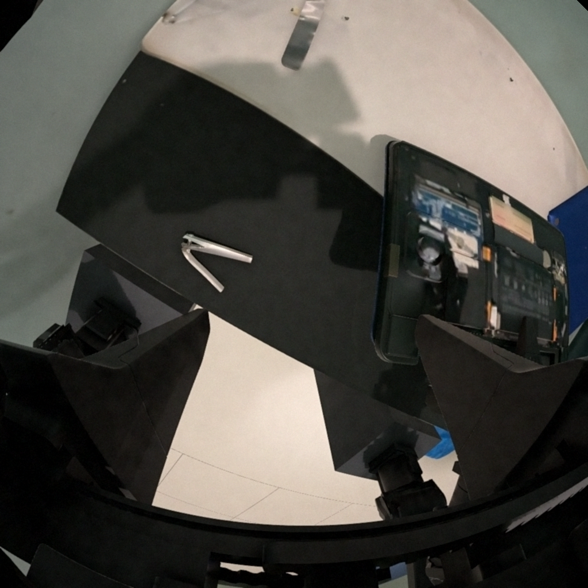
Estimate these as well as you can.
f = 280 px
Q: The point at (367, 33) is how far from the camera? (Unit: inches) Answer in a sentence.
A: The distance between the lens and the point at (367, 33) is 7.2 in.
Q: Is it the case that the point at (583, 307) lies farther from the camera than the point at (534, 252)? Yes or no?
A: yes
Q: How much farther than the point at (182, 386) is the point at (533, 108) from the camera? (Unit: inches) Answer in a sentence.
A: Compared with the point at (182, 386), the point at (533, 108) is farther from the lens by 4.8 in.
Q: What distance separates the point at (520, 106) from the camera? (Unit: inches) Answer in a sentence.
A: In camera coordinates, the point at (520, 106) has a depth of 8.1 in.
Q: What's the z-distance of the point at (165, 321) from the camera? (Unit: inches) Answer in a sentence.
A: The estimated depth of the point at (165, 321) from the camera is 11.1 in.
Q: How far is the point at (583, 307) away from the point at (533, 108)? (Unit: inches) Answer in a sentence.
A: The distance of the point at (583, 307) from the point at (533, 108) is about 14.0 in.
